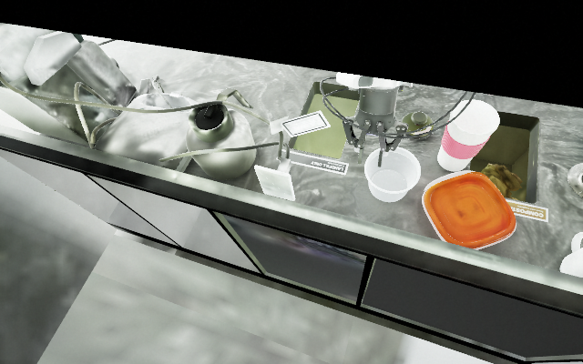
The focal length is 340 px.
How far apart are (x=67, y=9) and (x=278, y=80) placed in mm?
692

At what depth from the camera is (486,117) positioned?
27.60 inches

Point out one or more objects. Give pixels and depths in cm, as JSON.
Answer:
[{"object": "food container", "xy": [465, 171], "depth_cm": 74.6}, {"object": "white cup", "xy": [456, 148], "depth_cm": 71.5}]

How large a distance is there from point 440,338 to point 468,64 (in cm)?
142.7

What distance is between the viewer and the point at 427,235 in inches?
29.01

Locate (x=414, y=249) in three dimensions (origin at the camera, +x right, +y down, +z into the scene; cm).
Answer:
(22.9, 12.6, 63.3)

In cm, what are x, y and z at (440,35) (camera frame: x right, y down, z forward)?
(10.8, -10.6, 24.8)

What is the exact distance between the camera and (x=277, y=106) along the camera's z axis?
0.965 meters

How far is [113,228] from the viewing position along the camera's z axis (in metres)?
1.802

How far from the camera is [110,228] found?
178.4 centimetres

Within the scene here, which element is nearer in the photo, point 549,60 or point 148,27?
point 549,60

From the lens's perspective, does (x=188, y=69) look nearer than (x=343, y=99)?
Yes

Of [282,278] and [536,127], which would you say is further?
[282,278]

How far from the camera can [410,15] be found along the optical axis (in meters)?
0.242

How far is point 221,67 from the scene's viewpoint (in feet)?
3.514

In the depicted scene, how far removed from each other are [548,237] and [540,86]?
592 mm

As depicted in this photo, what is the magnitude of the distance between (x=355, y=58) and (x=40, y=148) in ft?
3.076

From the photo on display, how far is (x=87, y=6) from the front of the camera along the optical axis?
0.347 metres
